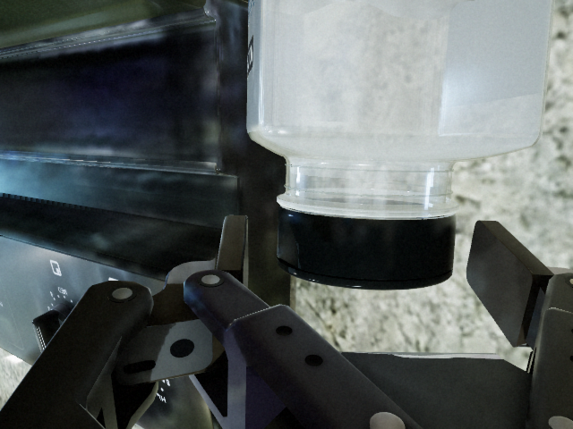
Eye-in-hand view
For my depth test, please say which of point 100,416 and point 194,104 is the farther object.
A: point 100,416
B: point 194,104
B
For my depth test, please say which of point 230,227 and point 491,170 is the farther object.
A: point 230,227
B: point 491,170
B
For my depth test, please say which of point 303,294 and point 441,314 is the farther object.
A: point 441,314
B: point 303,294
B
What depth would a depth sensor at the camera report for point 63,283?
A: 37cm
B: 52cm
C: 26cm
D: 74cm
A
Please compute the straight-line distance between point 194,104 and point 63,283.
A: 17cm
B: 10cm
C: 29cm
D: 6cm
A
